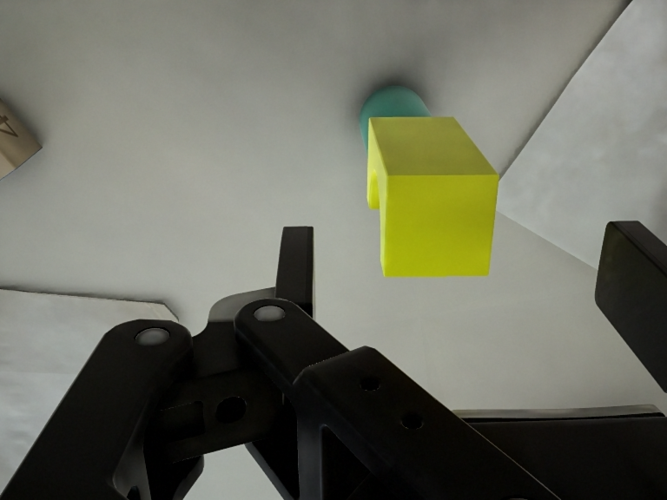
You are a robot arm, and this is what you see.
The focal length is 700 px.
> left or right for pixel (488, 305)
Going by the photo, right.
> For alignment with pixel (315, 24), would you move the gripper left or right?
Pretty sure it's left.
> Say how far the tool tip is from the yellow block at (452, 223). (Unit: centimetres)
Distance is 1.6 centimetres.
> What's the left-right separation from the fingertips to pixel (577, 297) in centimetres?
Approximately 9.2 centimetres right.
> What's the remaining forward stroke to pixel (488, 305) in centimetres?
Roughly 13.7 centimetres ahead of the tips.
